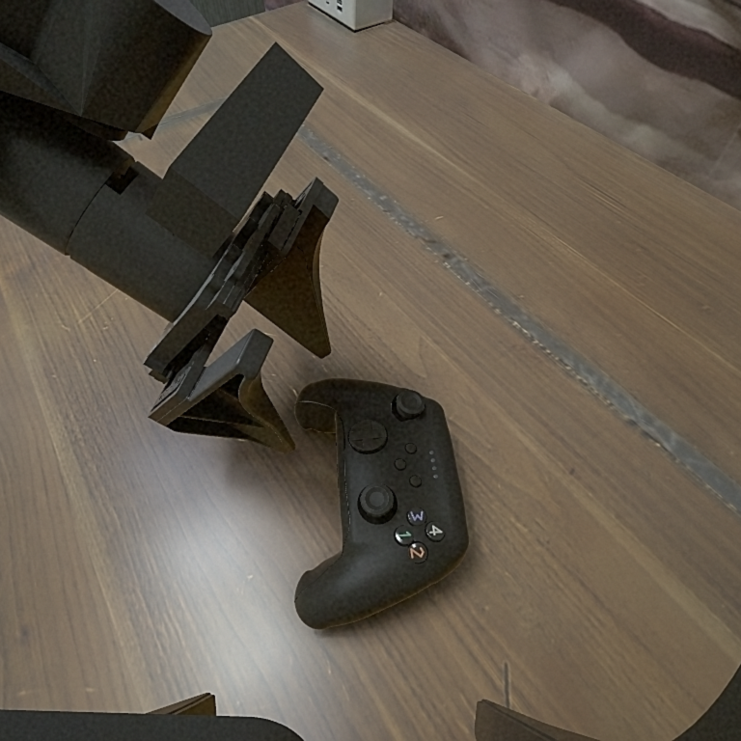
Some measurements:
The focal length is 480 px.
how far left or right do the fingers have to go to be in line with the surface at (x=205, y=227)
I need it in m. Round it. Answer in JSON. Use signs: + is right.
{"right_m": -0.05}
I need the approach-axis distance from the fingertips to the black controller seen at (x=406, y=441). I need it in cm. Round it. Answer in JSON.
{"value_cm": 16}
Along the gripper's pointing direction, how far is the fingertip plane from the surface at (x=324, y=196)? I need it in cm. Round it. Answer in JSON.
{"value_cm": 16}
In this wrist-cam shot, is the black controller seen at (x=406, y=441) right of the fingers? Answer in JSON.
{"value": true}
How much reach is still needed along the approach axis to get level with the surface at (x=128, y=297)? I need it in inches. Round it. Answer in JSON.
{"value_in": 13}
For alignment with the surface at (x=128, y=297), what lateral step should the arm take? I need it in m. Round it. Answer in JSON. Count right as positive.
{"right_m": -0.20}
